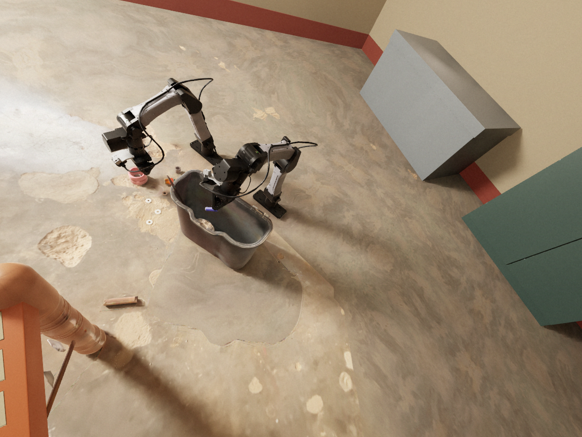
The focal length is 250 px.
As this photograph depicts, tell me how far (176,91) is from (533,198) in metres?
2.108

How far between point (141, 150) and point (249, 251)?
2.071 feet

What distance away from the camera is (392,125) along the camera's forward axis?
2.206m

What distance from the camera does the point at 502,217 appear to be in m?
1.704

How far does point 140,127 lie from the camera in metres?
0.997

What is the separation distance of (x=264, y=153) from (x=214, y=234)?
0.341 m

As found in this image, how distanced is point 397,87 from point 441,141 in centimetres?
61.9

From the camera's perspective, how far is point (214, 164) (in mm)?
1412

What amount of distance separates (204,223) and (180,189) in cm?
20.8

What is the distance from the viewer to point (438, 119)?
6.075ft

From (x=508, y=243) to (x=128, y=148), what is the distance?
235.4cm

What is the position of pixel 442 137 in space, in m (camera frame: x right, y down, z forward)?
(1.137, -0.603, 1.852)

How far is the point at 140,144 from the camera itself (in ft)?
3.489

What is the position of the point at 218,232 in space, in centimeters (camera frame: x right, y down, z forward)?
(-26.7, 5.3, 92.1)

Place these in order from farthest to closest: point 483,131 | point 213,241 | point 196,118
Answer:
point 483,131 → point 196,118 → point 213,241

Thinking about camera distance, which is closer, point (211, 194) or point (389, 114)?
point (211, 194)

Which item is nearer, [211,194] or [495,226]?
[211,194]

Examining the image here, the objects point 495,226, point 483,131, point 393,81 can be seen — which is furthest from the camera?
point 393,81

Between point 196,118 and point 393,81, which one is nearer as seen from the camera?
point 196,118

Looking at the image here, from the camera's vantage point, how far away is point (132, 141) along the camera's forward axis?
1033mm

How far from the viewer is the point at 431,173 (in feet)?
6.506

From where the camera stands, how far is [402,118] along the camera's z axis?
6.914ft

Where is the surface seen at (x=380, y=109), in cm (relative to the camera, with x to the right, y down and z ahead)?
(81.9, -99.2, 228.2)
